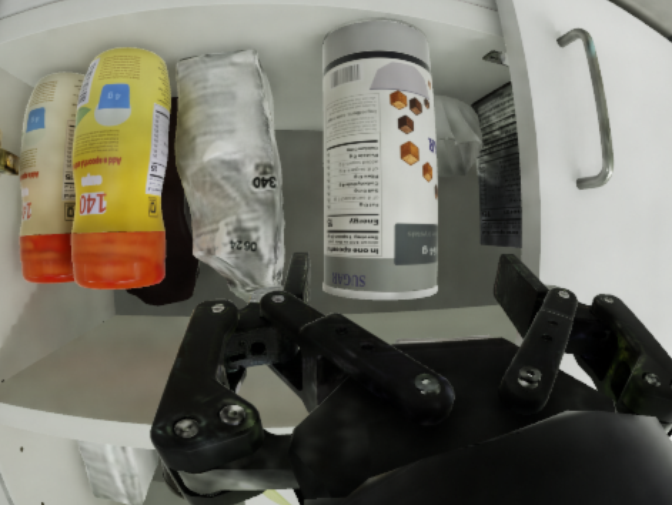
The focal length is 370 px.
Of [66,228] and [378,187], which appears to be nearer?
[378,187]

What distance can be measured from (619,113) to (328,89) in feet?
0.731

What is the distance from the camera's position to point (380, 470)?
0.060 metres

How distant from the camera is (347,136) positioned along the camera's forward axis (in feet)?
0.697

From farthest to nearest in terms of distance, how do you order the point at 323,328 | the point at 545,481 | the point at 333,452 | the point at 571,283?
the point at 571,283
the point at 323,328
the point at 333,452
the point at 545,481

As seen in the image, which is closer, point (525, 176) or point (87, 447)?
point (525, 176)

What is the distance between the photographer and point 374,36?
0.660ft

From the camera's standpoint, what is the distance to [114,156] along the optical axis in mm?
203

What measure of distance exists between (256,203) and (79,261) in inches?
5.11

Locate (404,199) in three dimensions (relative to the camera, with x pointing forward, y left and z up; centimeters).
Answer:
(20.8, -4.0, 3.1)

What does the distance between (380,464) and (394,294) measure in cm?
15.2

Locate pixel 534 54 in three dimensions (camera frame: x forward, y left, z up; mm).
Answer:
(191, -131, 127)

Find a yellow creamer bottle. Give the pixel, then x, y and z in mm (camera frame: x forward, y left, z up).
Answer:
(131,184), at (215, 135, 45)

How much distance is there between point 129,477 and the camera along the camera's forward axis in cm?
29.8

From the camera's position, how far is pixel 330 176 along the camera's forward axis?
0.226 metres

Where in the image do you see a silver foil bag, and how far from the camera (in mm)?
(240, 174), 244 mm

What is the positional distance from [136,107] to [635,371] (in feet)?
0.938

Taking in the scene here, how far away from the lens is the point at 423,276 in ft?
0.711

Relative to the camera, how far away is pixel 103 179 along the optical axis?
203 mm
